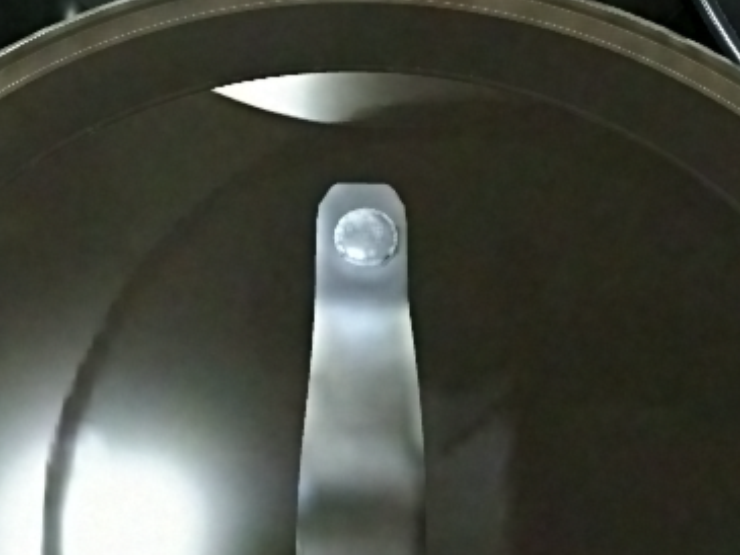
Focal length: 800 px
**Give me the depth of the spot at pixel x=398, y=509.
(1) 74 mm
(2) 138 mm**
(1)

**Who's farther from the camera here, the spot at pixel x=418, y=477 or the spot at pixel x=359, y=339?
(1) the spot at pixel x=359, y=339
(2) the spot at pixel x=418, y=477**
(1)

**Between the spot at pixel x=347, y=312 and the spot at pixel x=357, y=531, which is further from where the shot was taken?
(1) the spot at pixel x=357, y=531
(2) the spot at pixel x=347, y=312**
(2)

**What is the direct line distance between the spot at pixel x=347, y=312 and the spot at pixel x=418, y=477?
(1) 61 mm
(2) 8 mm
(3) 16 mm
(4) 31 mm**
(4)

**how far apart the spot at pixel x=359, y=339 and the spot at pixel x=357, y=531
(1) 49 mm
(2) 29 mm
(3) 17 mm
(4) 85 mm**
(2)

